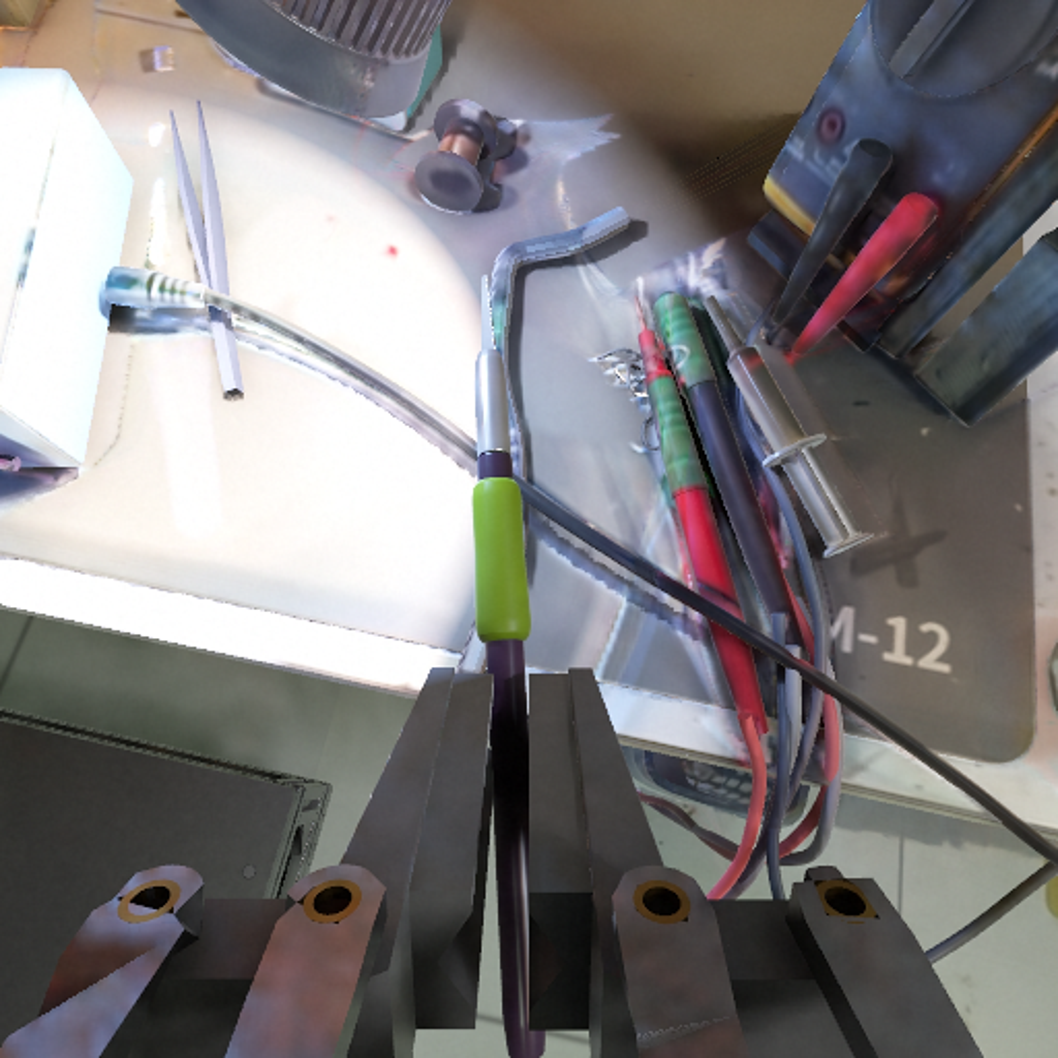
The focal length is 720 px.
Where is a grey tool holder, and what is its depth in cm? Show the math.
Position in the image: (994, 364)
Endpoints: (983, 300), (1047, 359)
Span in pixels = √((1047 - 983)² + (359 - 300)²) = 87 px
Real span ≈ 2.6 cm
Distance from the camera = focal length × real span / span in pixels = 720 × 2.6 / 87 = 21.5 cm
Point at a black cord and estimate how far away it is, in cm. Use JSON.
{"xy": [848, 697], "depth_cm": 21.1}
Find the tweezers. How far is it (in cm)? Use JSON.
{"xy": [213, 259], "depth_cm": 24.5}
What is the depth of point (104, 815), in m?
0.519
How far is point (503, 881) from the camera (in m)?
0.131
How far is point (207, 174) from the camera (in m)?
0.256
